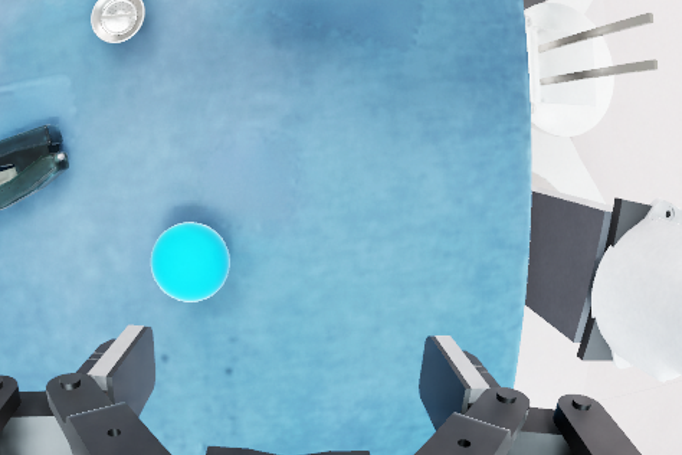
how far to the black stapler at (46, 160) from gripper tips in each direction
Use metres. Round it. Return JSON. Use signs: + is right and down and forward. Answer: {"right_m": -0.20, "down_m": -0.06, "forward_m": 0.23}
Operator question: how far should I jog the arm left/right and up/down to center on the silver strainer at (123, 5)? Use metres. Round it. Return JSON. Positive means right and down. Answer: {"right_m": -0.14, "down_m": -0.18}
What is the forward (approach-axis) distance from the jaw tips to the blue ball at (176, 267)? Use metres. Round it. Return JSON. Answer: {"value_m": 0.19}
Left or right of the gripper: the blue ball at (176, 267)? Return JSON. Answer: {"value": "left"}
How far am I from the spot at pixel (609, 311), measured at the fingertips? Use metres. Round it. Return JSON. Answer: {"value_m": 0.40}
